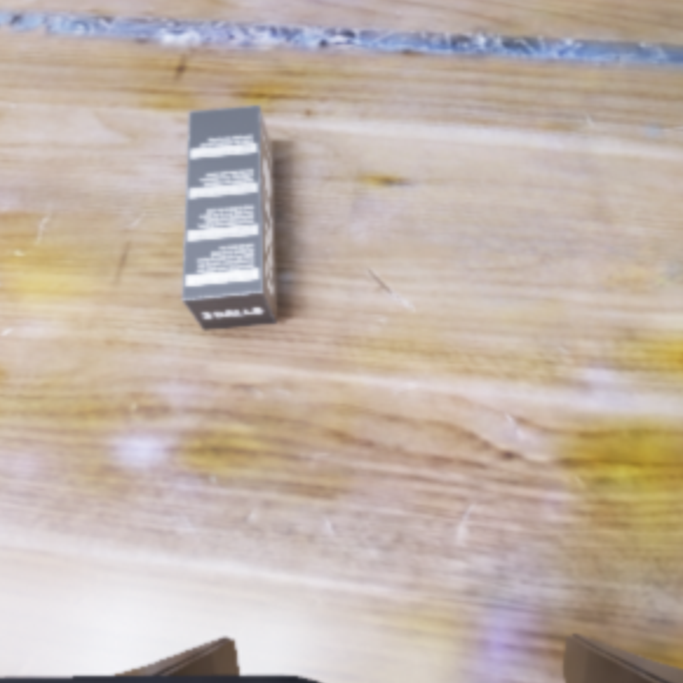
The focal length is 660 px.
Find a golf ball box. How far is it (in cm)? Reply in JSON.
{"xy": [231, 200], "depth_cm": 37.7}
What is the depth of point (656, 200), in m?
0.42
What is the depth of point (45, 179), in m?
0.44
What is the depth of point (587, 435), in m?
0.36
